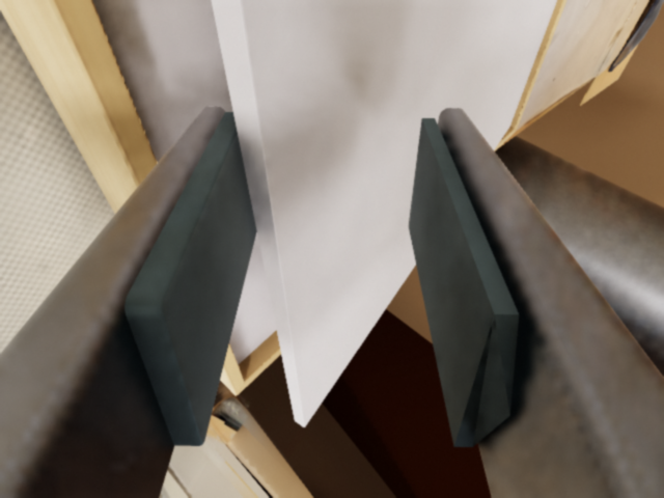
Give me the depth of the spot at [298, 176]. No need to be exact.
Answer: approximately 8 cm
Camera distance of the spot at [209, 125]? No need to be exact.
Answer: approximately 7 cm
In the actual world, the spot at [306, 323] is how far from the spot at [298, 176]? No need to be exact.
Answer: approximately 5 cm
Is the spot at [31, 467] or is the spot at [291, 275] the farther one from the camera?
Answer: the spot at [291, 275]
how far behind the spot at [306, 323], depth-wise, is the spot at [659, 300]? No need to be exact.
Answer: approximately 32 cm
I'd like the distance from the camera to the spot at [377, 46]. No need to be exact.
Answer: approximately 8 cm
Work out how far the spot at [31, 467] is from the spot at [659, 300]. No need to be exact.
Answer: approximately 52 cm
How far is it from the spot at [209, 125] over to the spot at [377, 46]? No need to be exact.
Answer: approximately 3 cm
